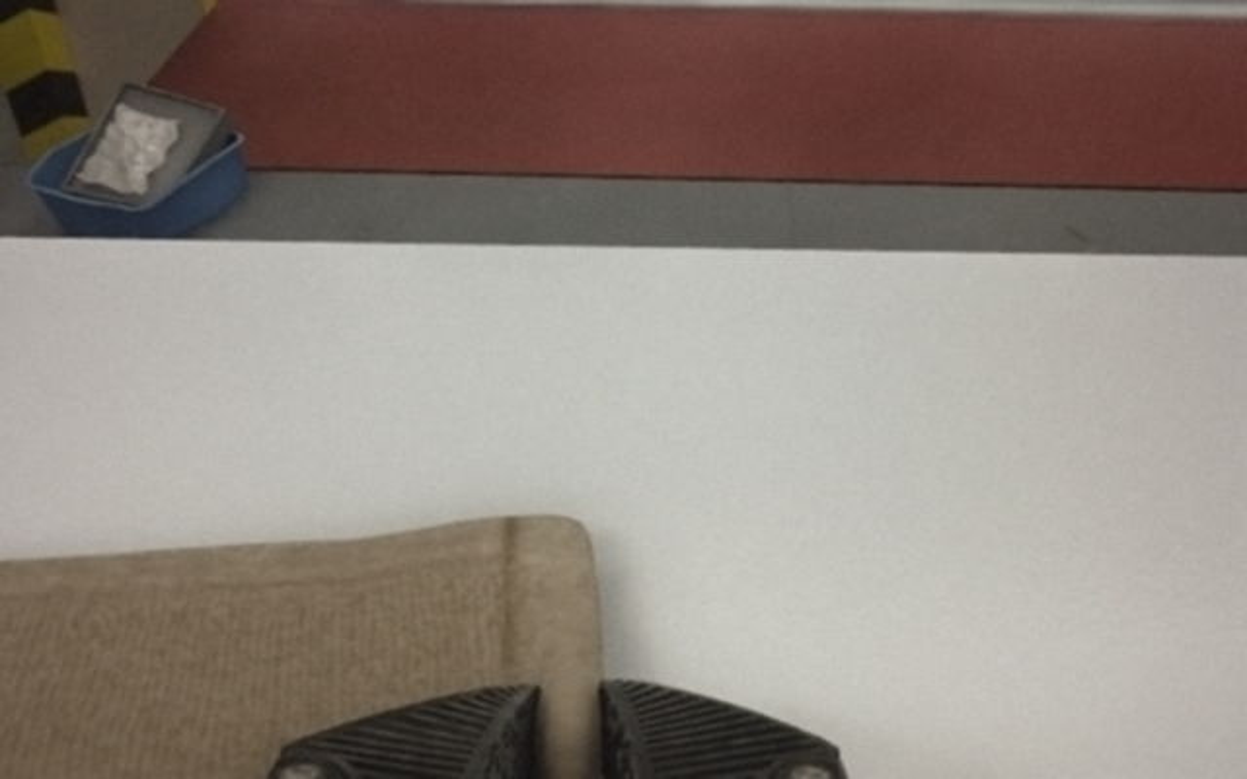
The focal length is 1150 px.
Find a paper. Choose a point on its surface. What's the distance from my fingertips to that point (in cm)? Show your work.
Where the fingertips would meet: pixel (571, 717), depth: about 19.4 cm
Paper: pixel (151, 137), depth: about 187.9 cm
Forward = object depth - fingertip depth = 187.9 - 19.4 = 168.5 cm
Right of the fingertips: about -76.0 cm
Down from the fingertips: about -46.6 cm
Distance = sqrt(forward^2 + right^2 + down^2) = sqrt(168.5^2 + (-76.0)^2 + (-46.6)^2) = 190.6 cm
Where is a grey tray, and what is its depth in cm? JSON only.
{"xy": [209, 135], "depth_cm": 188.7}
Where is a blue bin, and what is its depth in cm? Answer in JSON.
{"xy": [71, 215], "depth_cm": 181.4}
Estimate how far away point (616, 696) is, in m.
0.18
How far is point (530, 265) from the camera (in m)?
0.33
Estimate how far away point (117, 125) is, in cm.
189.1
